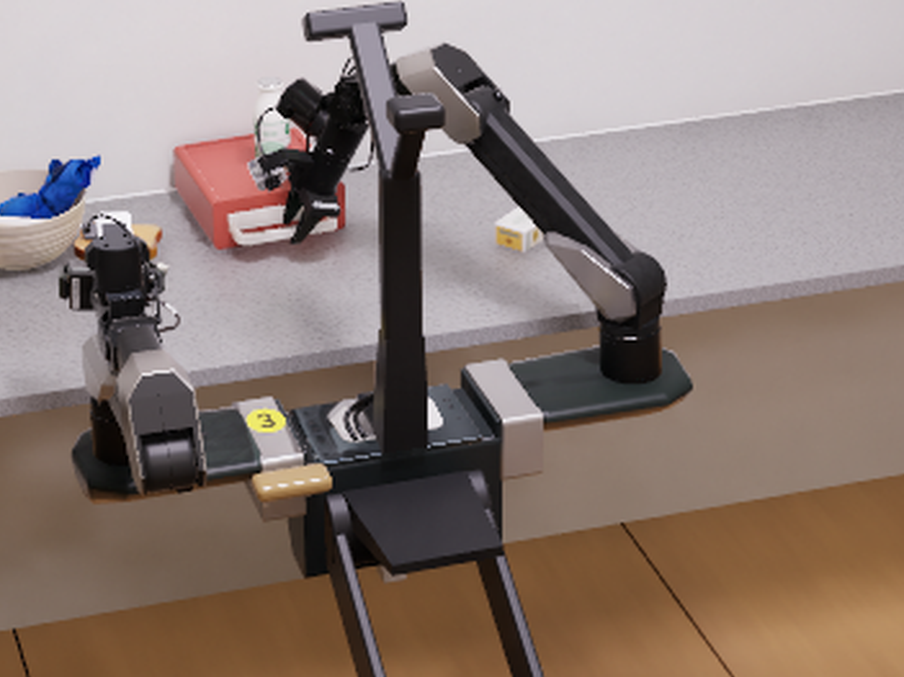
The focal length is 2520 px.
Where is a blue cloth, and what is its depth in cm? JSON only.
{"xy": [42, 202], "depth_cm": 355.2}
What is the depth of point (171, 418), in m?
2.77
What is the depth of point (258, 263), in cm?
353.7
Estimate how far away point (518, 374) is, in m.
3.26
